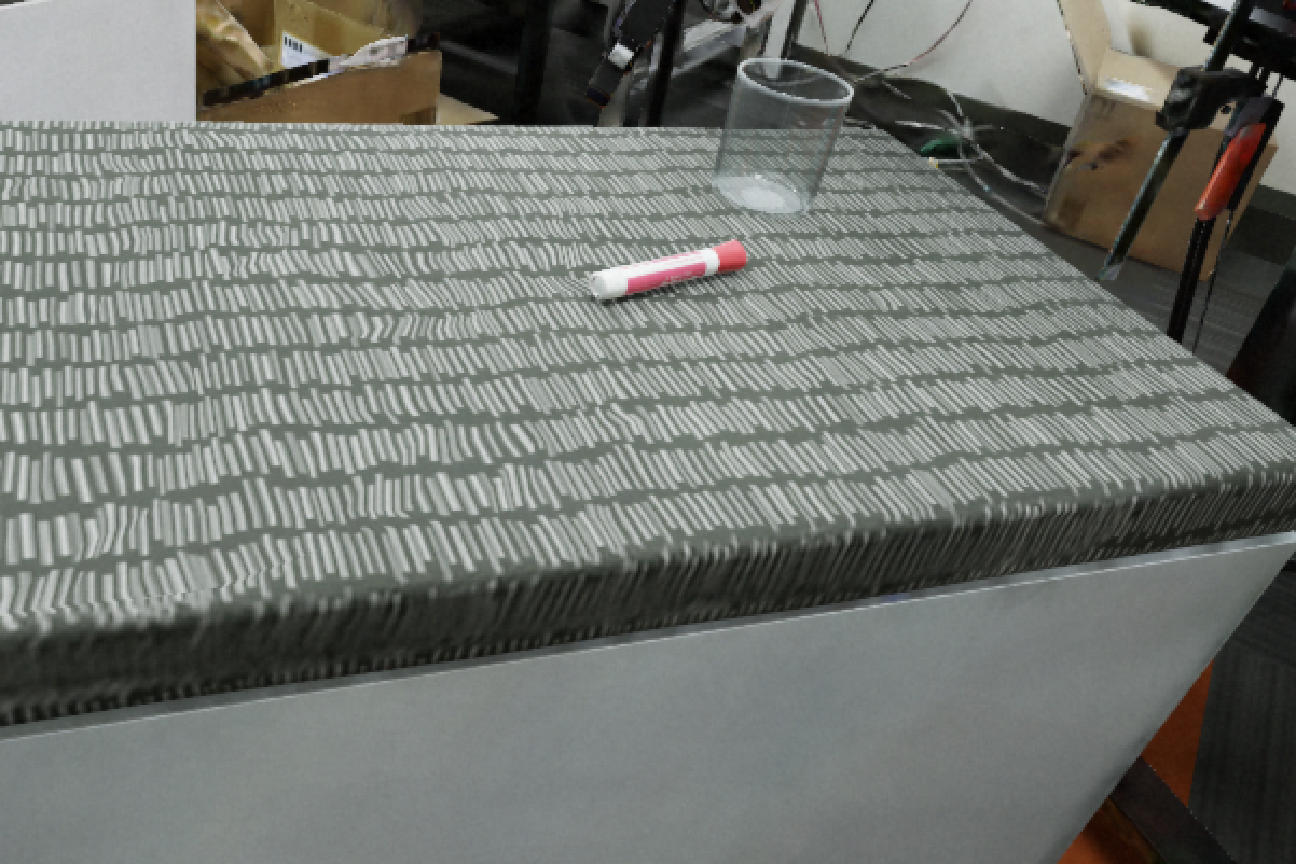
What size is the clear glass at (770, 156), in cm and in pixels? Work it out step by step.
Real size: about 11.9 cm
Opposite edges: (751, 213), (802, 62)
Size in the image = sqrt((802 - 751)^2 + (213 - 62)^2) = 159 px
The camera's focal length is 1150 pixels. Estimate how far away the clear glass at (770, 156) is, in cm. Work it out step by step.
Distance = focal length * real size / size in the image = 1150 * 11.9 / 159 = 86.1 cm
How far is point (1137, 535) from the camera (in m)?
0.634
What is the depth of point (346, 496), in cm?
51.3
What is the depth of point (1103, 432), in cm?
65.0
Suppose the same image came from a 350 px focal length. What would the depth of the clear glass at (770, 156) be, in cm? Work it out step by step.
Distance = focal length * real size / size in the image = 350 * 11.9 / 159 = 26.2 cm
